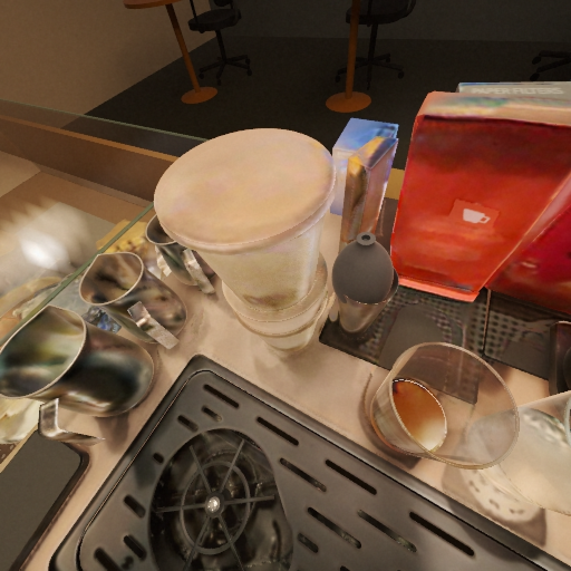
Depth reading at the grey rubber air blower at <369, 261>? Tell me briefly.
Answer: It's roughly 7.1 in from the lens.
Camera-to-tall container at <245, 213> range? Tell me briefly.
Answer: I'd estimate 4.3 in.
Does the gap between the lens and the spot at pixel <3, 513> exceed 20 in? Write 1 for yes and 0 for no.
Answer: 0
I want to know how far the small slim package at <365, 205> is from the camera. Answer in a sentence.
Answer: The camera is 9.7 in from the small slim package at <365, 205>.
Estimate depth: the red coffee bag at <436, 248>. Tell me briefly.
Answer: It's roughly 9.9 in from the lens.
